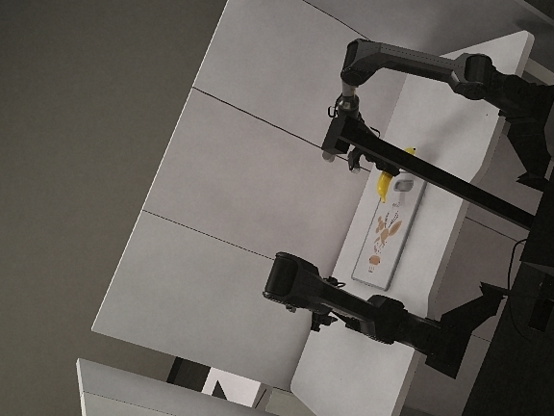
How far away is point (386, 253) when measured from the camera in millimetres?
1808

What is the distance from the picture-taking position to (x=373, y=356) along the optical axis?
66.35 inches

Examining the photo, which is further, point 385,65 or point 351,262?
point 351,262

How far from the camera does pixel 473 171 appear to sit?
1588mm

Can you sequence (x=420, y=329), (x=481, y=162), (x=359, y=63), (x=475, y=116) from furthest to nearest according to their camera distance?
1. (x=475, y=116)
2. (x=481, y=162)
3. (x=359, y=63)
4. (x=420, y=329)

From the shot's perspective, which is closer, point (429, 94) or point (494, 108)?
point (494, 108)

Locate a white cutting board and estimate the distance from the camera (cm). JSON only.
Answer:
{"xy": [376, 245], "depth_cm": 187.7}

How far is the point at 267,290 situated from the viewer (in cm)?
123.9

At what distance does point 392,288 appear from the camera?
172.6 centimetres

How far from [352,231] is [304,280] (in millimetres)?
875

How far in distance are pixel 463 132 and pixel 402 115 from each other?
15.51 inches

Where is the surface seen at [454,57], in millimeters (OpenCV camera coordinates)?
(549, -466, 1900)

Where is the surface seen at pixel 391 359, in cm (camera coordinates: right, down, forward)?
(29.9, 39.4, 160.4)

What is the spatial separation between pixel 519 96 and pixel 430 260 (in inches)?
18.53

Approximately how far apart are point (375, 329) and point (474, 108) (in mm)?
727

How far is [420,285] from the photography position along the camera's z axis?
1611mm

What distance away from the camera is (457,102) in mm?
1787

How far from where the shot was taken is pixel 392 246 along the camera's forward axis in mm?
1790
